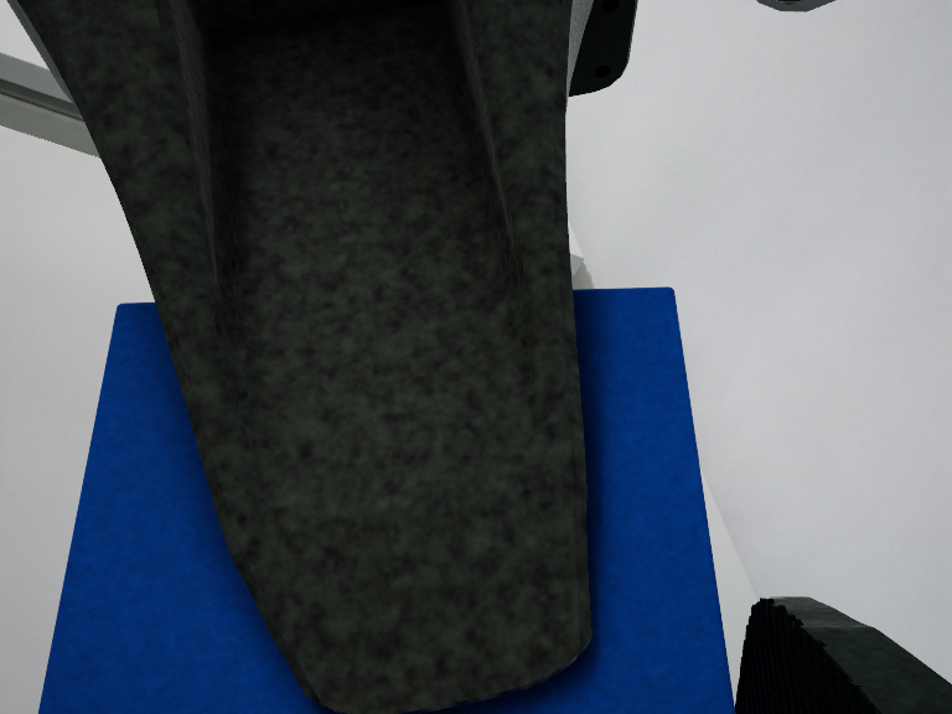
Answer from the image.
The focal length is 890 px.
How far forward along the gripper's axis does pixel x=251, y=151 sit relative to the gripper's fingertips?

1.0 cm

How should I move — left/right, up/down — so the gripper aims at pixel x=251, y=151?
1) left by 0.9 cm; down by 4.8 cm
2) left by 0.9 cm; up by 4.8 cm

2)

State the distance between the gripper fingertips and pixel x=283, y=57.
1) 0.9 cm
2) 5.9 cm
3) 1.7 cm
4) 3.1 cm

2)

If I wanted my jaws lined up with pixel x=314, y=15, how far would I slide sideways?

left by 0.4 cm

How far forward until the jaws are level with pixel x=314, y=15?
1) 2.1 cm
2) 4.6 cm

1)

